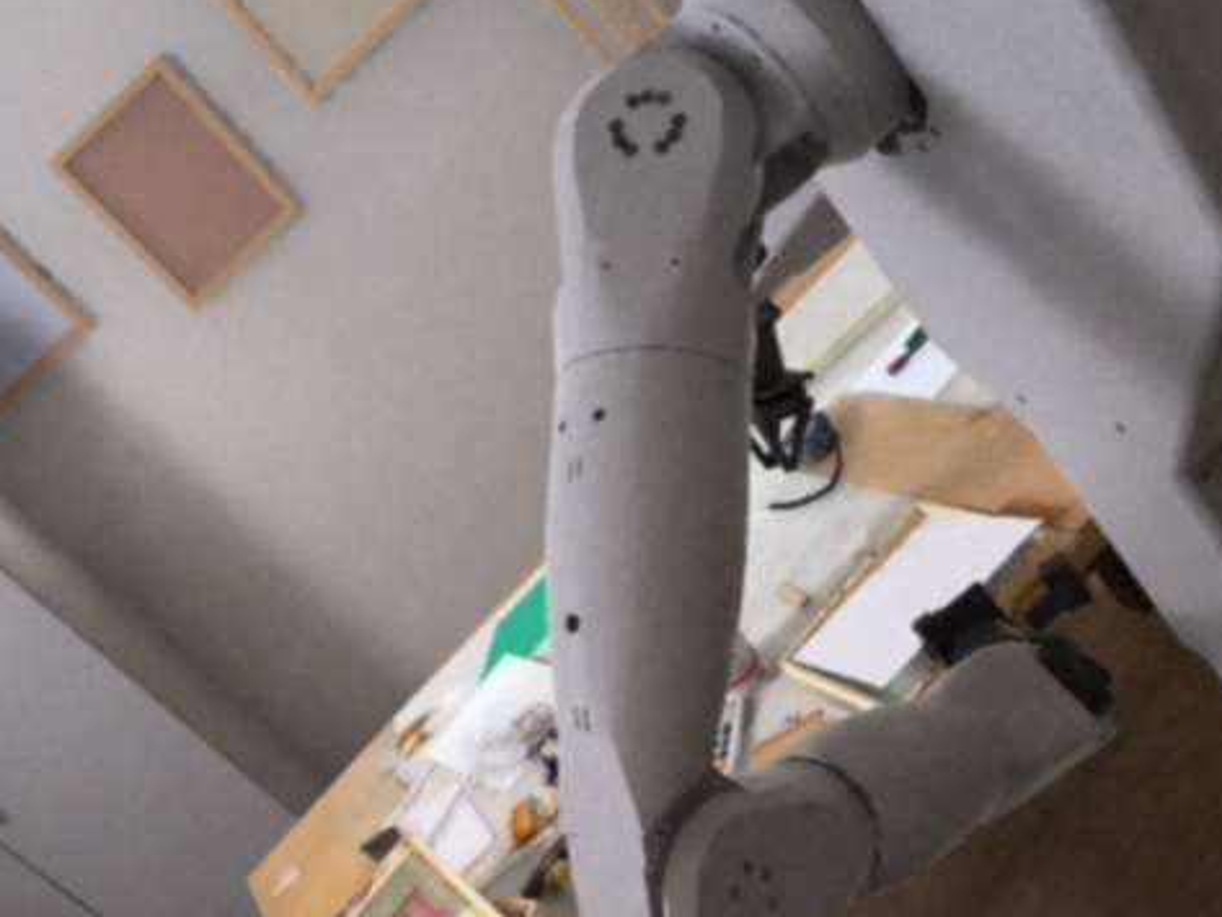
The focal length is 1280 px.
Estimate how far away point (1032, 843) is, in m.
2.098
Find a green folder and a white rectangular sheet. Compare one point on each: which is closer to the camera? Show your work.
Green folder: at (528, 631), depth ≈ 180.5 cm
White rectangular sheet: at (959, 543), depth ≈ 126.4 cm
Compare the depths: 126.4 < 180.5
Answer: white rectangular sheet
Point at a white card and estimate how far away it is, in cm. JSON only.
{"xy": [461, 843], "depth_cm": 154.2}
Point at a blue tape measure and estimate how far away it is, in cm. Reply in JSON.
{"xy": [820, 430], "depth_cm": 157.5}
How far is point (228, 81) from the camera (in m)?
2.817
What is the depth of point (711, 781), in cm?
69.0
